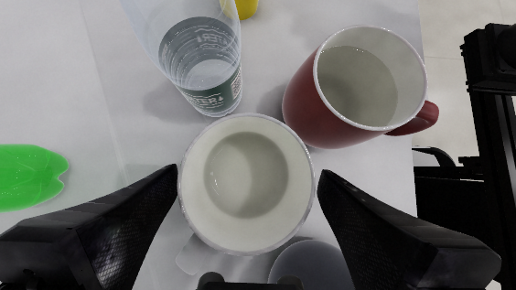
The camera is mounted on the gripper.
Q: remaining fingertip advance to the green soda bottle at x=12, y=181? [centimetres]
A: approximately 0.8 centimetres
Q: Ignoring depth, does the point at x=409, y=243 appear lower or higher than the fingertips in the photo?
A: lower
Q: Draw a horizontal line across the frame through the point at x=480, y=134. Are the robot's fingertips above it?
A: no
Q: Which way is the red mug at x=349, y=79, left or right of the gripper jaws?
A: right
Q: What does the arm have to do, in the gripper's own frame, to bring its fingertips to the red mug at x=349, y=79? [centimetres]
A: right 8.5 centimetres / up 6.5 centimetres / forward 4.9 centimetres
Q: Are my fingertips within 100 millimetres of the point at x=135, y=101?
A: no
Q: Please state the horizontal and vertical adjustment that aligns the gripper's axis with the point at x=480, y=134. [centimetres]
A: right 39.4 centimetres / down 3.1 centimetres
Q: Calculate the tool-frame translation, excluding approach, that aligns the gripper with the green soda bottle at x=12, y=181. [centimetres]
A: left 18.9 centimetres / down 1.1 centimetres
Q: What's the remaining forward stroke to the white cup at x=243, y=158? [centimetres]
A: approximately 6.2 centimetres
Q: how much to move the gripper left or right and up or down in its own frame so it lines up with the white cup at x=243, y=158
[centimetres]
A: left 0.6 centimetres / down 1.9 centimetres
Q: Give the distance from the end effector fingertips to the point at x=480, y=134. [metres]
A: approximately 0.432 metres
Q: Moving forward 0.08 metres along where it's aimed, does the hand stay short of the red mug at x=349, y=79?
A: no
